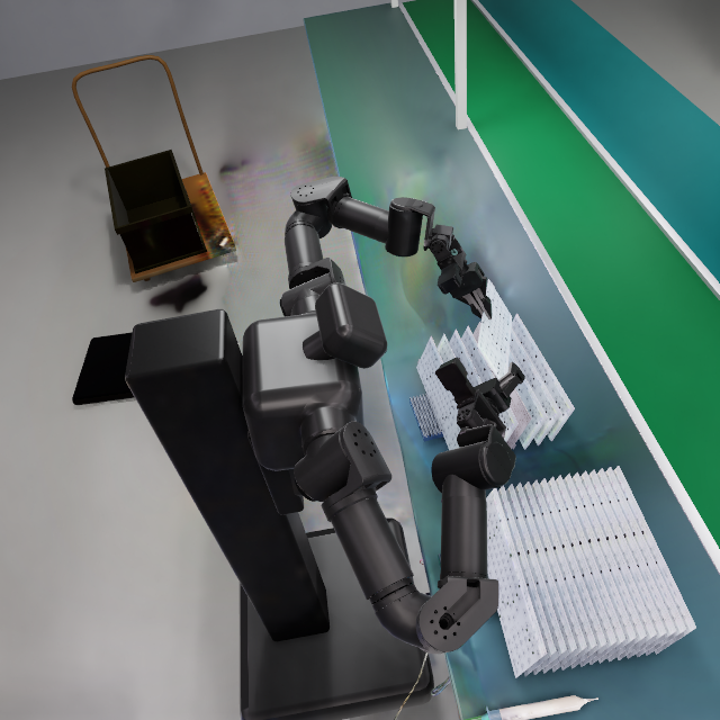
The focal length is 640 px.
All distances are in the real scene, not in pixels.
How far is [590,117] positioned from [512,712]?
98.35 inches

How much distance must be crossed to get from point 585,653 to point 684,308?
1.190 metres

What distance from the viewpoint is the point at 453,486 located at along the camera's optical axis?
1.063m

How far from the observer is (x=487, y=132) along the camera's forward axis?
9.507 ft

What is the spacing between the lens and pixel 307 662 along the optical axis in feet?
6.217

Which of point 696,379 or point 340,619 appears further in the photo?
point 340,619

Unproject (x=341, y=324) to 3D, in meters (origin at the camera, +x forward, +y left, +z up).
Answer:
(1.094, 0.032, 0.060)

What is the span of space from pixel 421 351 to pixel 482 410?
0.780 metres

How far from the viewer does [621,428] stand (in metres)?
1.696

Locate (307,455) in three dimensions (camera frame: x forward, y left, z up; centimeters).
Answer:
(109.9, 9.0, -16.3)

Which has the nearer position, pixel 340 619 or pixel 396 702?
pixel 396 702

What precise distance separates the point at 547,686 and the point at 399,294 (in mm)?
1274

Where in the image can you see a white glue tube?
(534,712)

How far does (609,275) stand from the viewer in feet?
7.007

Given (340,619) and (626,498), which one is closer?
(626,498)

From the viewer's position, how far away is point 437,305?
6.942ft

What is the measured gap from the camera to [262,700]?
6.024ft

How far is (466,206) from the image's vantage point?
8.172 ft
